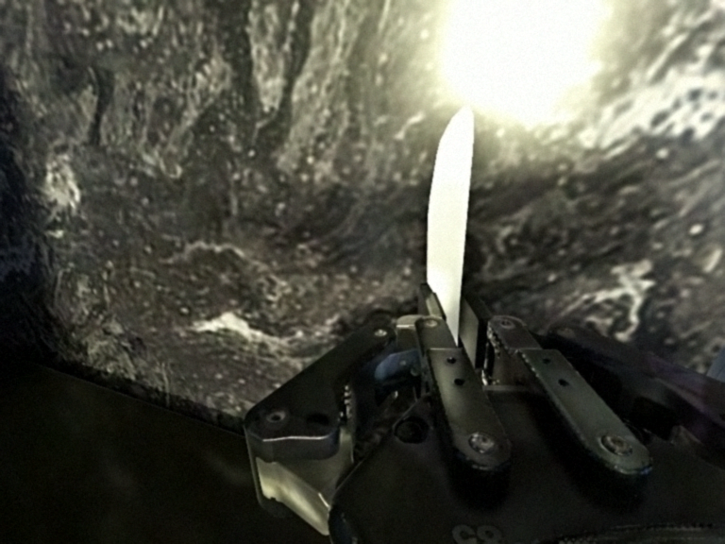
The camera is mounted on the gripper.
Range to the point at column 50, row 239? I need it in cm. 23.0
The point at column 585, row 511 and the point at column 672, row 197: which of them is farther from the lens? point at column 672, row 197
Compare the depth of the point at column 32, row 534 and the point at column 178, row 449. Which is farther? point at column 178, row 449
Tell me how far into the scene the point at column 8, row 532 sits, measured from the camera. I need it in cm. 15.8
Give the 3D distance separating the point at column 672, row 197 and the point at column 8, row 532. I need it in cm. 32.3
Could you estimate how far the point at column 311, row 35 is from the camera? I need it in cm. 14.6
